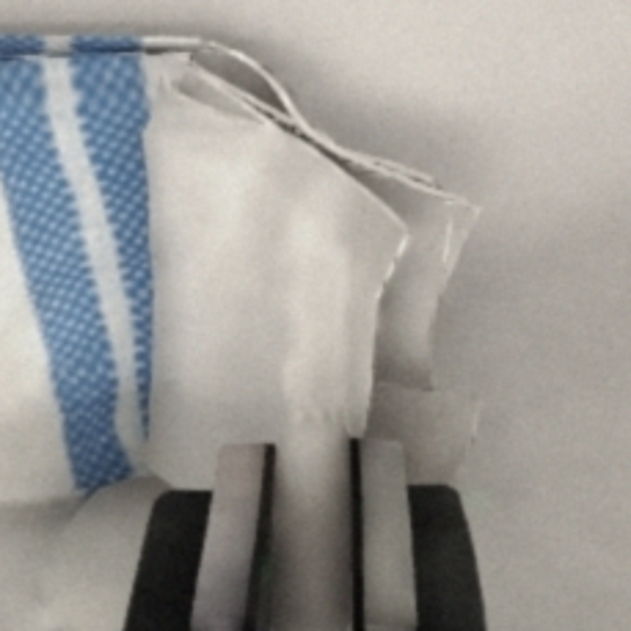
point 574,227 observed depth	235 mm.
point 6,315 observed depth	196 mm.
point 436,122 depth from viewpoint	223 mm.
